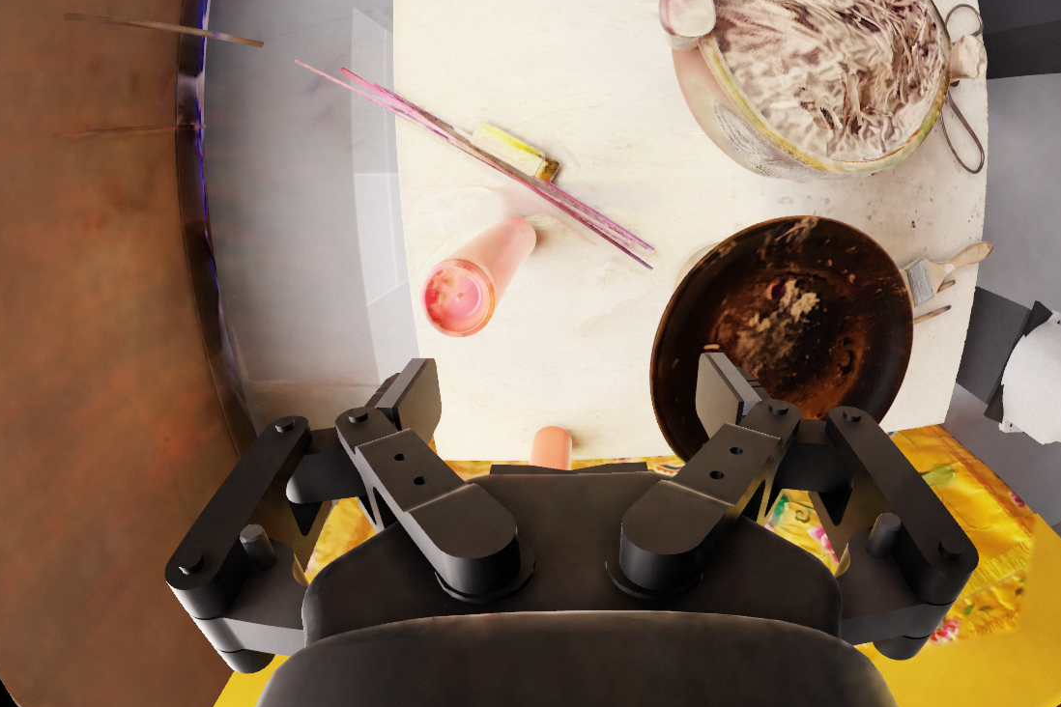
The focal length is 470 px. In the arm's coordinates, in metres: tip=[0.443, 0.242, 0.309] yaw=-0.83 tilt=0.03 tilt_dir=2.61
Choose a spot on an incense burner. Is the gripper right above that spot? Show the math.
Incense burner: pixel (786, 72)
Where the gripper would land: (576, 250)
Offset right in the picture ≈ 0.113 m
Offset up in the picture ≈ 0.125 m
Picture right, in the arm's axes = (cos(yaw), sin(yaw)) = (cos(-0.83), sin(-0.83)) = (0.675, -0.738)
Picture up, in the arm's axes = (-sin(yaw), cos(yaw)) = (0.738, 0.675)
Move = offset right × picture right + offset up × picture up = 0.113 × (0.675, -0.738) + 0.125 × (0.738, 0.675) = (0.169, 0.001) m
Goal = tip + move = (0.443, 0.242) + (0.169, 0.001) = (0.612, 0.243) m
Distance to move = √(0.169² + 0.001²) = 0.169 m
Lined up (within 0.02 m)? 0.169 ≥ 0.02, so no
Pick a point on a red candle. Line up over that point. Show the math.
Red candle: pixel (475, 284)
Where the gripper would land: (576, 250)
Offset right in the picture ≈ -0.045 m
Offset up in the picture ≈ 0.016 m (measured parallel to the ground, though from here the point appears below the landing spot)
Picture right, in the arm's axes = (cos(yaw), sin(yaw)) = (cos(-0.83), sin(-0.83)) = (0.675, -0.738)
Picture up, in the arm's axes = (-sin(yaw), cos(yaw)) = (0.738, 0.675)
Move = offset right × picture right + offset up × picture up = -0.045 × (0.675, -0.738) + 0.016 × (0.738, 0.675) = (-0.019, 0.044) m
Goal = tip + move = (0.443, 0.242) + (-0.019, 0.044) = (0.424, 0.286) m
Distance to move = √((-0.019)² + 0.044²) = 0.048 m
Lined up to begin with (within 0.02 m)? 0.048 ≥ 0.02, so no
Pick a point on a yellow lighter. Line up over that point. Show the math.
Yellow lighter: pixel (495, 144)
Where the gripper would land: (576, 250)
Offset right in the picture ≈ -0.064 m
Offset up in the picture ≈ 0.093 m
Picture right, in the arm's axes = (cos(yaw), sin(yaw)) = (cos(-0.83), sin(-0.83)) = (0.675, -0.738)
Picture up, in the arm's axes = (-sin(yaw), cos(yaw)) = (0.738, 0.675)
Move = offset right × picture right + offset up × picture up = -0.064 × (0.675, -0.738) + 0.093 × (0.738, 0.675) = (0.025, 0.110) m
Goal = tip + move = (0.443, 0.242) + (0.025, 0.110) = (0.468, 0.352) m
Distance to move = √(0.025² + 0.110²) = 0.113 m
Lined up to begin with (within 0.02 m)? 0.113 ≥ 0.02, so no
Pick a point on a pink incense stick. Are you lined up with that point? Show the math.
Pink incense stick: pixel (412, 113)
Where the gripper would land: (576, 250)
Offset right in the picture ≈ -0.136 m
Offset up in the picture ≈ 0.124 m
Picture right, in the arm's axes = (cos(yaw), sin(yaw)) = (cos(-0.83), sin(-0.83)) = (0.675, -0.738)
Picture up, in the arm's axes = (-sin(yaw), cos(yaw)) = (0.738, 0.675)
Move = offset right × picture right + offset up × picture up = -0.136 × (0.675, -0.738) + 0.124 × (0.738, 0.675) = (0.000, 0.184) m
Goal = tip + move = (0.443, 0.242) + (0.000, 0.184) = (0.443, 0.426) m
Distance to move = √(0.000² + 0.184²) = 0.184 m
Lined up (within 0.02 m)? 0.184 ≥ 0.02, so no
